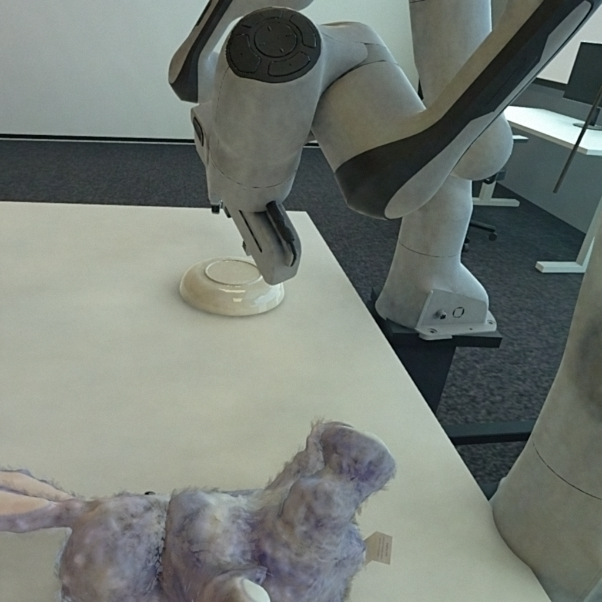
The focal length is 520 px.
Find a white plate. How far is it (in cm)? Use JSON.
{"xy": [231, 297], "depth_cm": 82.9}
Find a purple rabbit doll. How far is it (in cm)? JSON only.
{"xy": [310, 527], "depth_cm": 37.0}
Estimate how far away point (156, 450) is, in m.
0.569
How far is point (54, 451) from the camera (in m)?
0.552
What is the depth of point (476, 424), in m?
1.620
